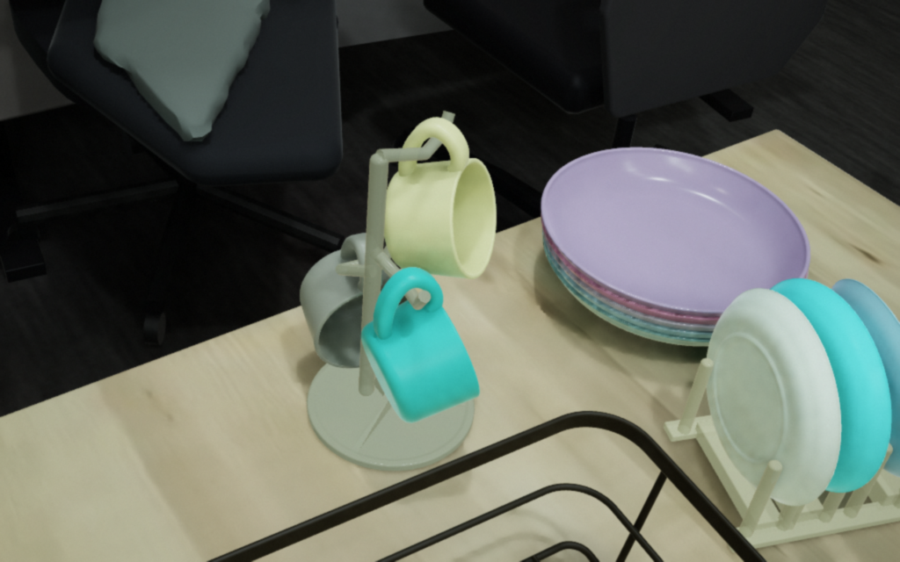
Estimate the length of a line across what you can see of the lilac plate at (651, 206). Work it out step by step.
Actual size ≈ 17.5 cm
Opposite edges: (541, 198), (809, 265)
Apparent size = √((809 − 541)² + (265 − 198)²) = 276 px
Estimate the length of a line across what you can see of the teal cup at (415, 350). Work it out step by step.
Actual size ≈ 7.4 cm
Opposite edges: (387, 282), (440, 411)
Apparent size = √((440 − 387)² + (411 − 282)²) = 139 px
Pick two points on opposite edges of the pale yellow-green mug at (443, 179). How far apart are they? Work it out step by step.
Actual size ≈ 7.8 cm
Opposite edges: (436, 274), (448, 121)
Apparent size = √((448 − 436)² + (274 − 121)²) = 153 px
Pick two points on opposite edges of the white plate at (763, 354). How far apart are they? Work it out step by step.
Actual size ≈ 11.0 cm
Opposite edges: (746, 290), (800, 505)
Apparent size = √((800 − 746)² + (505 − 290)²) = 222 px
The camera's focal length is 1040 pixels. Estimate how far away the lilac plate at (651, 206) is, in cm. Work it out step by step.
Distance from the camera = focal length × actual size / apparent size = 1040 × 17.5 / 276 = 65.9 cm
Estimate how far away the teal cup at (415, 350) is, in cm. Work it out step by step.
Distance from the camera = focal length × actual size / apparent size = 1040 × 7.4 / 139 = 55.4 cm
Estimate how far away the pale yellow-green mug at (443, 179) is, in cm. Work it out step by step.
Distance from the camera = focal length × actual size / apparent size = 1040 × 7.8 / 153 = 53.0 cm
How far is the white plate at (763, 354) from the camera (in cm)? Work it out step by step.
Distance from the camera = focal length × actual size / apparent size = 1040 × 11.0 / 222 = 51.5 cm
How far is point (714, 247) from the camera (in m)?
0.69
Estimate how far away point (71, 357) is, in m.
1.76
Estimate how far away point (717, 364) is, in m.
0.55
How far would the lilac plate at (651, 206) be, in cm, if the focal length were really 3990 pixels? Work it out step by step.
Distance from the camera = focal length × actual size / apparent size = 3990 × 17.5 / 276 = 253.0 cm
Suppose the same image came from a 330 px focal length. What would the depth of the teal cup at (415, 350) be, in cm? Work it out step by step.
Distance from the camera = focal length × actual size / apparent size = 330 × 7.4 / 139 = 17.6 cm
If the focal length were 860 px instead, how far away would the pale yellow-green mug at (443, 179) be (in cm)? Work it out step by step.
Distance from the camera = focal length × actual size / apparent size = 860 × 7.8 / 153 = 43.8 cm
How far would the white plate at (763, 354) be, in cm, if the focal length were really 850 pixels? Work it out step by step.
Distance from the camera = focal length × actual size / apparent size = 850 × 11.0 / 222 = 42.1 cm
